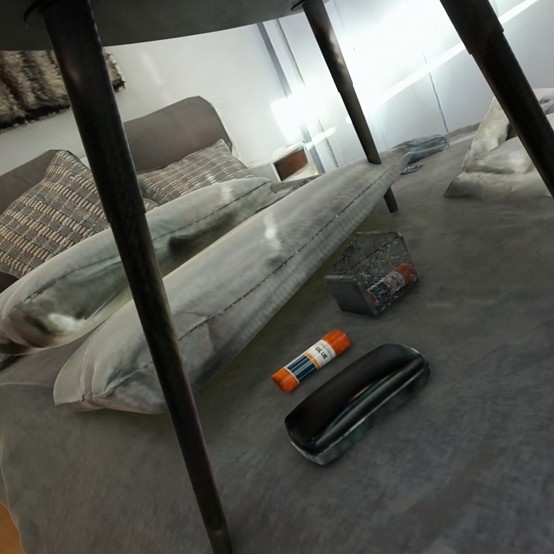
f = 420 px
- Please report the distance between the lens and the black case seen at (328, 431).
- ~39.2 cm.
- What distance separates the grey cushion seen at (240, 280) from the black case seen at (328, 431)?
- ~26.8 cm.
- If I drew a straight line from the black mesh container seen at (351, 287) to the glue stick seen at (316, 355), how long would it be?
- ~11.8 cm.
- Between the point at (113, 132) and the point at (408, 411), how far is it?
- ~36.1 cm.
